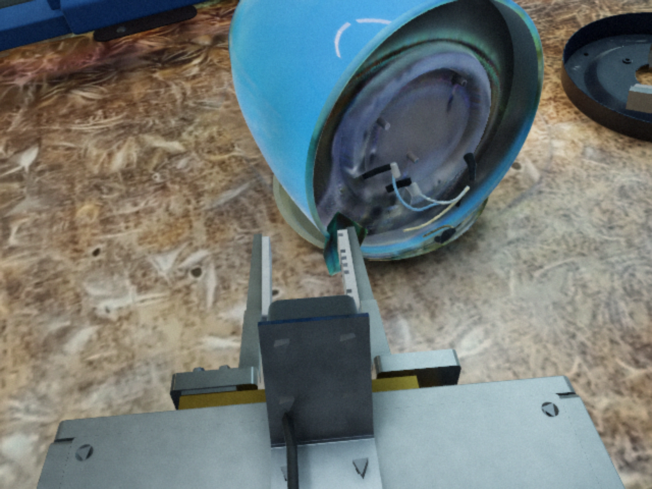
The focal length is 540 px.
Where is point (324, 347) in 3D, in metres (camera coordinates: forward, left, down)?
(0.133, 0.000, 0.025)

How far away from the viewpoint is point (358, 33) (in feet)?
0.792

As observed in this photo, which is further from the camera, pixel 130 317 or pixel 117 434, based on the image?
pixel 130 317

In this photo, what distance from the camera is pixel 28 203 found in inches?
16.66

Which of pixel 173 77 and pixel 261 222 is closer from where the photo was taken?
pixel 261 222

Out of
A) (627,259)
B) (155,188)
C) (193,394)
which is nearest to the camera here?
(193,394)

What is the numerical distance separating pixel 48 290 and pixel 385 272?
22.9 centimetres

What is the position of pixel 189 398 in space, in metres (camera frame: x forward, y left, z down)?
(0.158, 0.040, 0.045)

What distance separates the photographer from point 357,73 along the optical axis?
260 millimetres

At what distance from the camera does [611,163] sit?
0.395 metres

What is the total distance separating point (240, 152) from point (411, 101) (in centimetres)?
19.1

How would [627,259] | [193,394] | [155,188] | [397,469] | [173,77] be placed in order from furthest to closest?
[173,77] → [155,188] → [627,259] → [193,394] → [397,469]

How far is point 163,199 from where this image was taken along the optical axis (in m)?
0.413

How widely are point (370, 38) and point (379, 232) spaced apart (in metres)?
0.141

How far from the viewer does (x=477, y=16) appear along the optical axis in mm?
280

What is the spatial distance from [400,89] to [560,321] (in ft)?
0.548

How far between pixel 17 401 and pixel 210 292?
128mm

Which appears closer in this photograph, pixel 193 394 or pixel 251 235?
pixel 193 394

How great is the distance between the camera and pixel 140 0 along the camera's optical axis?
22.39 inches

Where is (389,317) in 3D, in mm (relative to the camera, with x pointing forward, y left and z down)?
(332, -39, 45)

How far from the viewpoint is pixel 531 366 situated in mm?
305

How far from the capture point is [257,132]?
12.20 inches

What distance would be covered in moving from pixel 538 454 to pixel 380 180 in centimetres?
19.6
